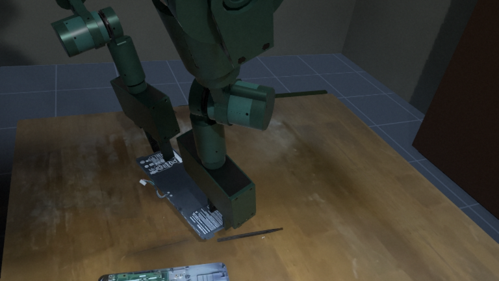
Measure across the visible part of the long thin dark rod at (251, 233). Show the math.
Real size ≈ 14.3 cm
Endpoints: (217, 240), (283, 228)
Size in the image = sqrt((283 - 217)^2 + (240 - 228)^2) = 67 px
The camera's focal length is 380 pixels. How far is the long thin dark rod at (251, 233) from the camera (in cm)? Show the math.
Distance from the camera = focal length * real size / size in the image = 380 * 14.3 / 67 = 81.1 cm
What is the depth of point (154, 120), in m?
0.69
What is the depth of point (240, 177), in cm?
55.2
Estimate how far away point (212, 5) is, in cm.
16.6
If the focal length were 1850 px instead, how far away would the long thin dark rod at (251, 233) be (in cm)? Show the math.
Distance from the camera = focal length * real size / size in the image = 1850 * 14.3 / 67 = 394.9 cm
